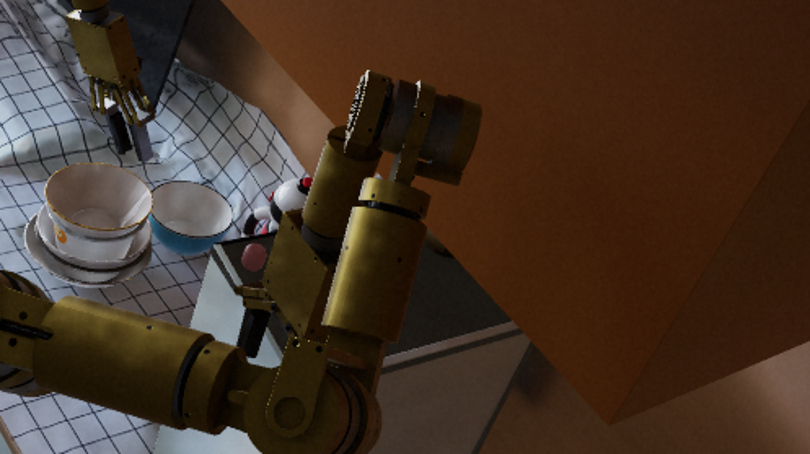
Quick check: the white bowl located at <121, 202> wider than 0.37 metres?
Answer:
No
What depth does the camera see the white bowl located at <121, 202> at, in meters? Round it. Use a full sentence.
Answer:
In this image, the depth of the white bowl located at <121, 202> is roughly 1.9 metres.
